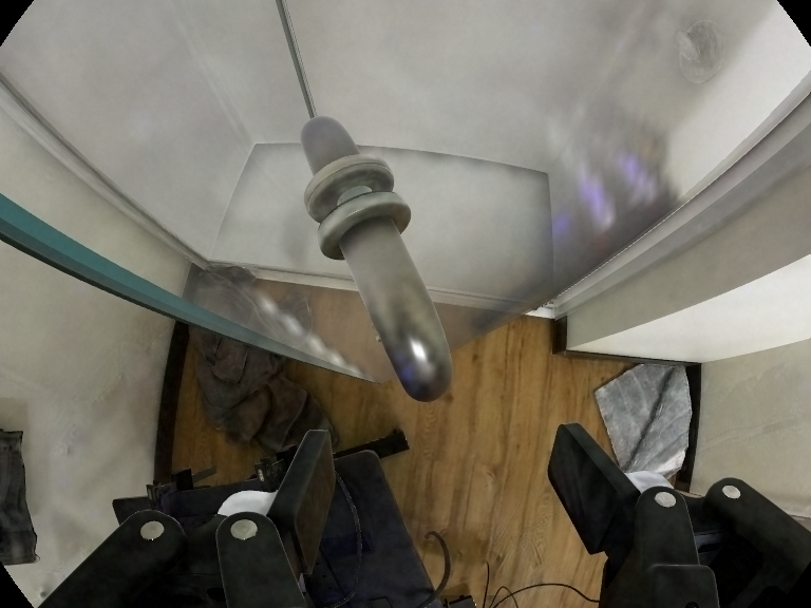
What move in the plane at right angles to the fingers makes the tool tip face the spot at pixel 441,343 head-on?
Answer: Approximately 2 mm left and 33 mm up.
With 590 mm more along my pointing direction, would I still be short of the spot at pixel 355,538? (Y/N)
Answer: N.
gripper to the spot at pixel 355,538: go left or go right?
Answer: For the spot at pixel 355,538, it's left.
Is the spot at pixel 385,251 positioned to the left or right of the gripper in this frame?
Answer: Left, I think.
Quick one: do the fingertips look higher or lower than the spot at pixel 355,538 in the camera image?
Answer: The fingertips are higher in the camera image.
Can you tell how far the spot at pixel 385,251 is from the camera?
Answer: The spot at pixel 385,251 sits about 92 mm away.
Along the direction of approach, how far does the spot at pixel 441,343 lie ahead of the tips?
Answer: 6 mm forward.
